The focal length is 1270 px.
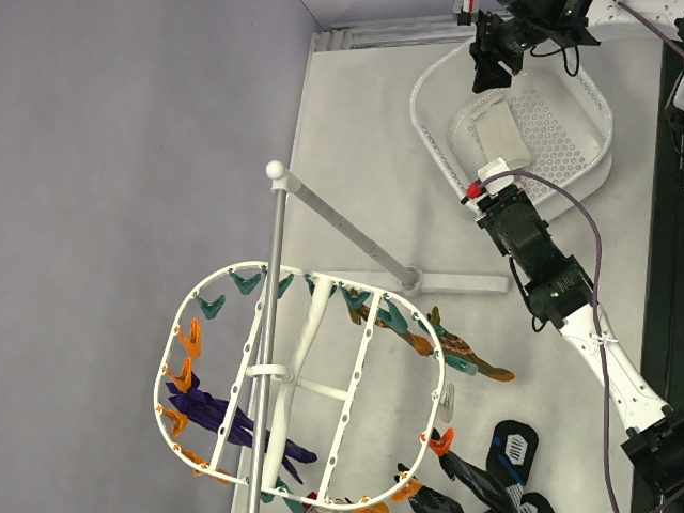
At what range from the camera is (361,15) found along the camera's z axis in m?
2.564

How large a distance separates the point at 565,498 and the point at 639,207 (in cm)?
51.5

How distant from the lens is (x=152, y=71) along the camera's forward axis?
204.2 centimetres

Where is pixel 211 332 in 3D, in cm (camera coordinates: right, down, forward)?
(-22.8, 13.3, 221.8)

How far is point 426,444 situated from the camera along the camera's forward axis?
1.749m

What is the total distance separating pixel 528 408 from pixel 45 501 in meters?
0.808

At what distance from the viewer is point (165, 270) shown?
6.819 ft

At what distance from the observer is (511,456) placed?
6.813 feet

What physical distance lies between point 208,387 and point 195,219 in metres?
0.295

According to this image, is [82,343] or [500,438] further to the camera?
[500,438]

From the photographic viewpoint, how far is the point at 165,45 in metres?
2.077

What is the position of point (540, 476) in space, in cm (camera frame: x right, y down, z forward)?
(32.5, 36.0, 207.4)

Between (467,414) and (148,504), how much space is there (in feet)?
1.819

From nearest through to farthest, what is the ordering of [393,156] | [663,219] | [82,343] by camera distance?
[82,343], [663,219], [393,156]

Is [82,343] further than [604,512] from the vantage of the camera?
No

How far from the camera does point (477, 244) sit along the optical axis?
2268 millimetres

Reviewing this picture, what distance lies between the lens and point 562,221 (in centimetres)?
222.1
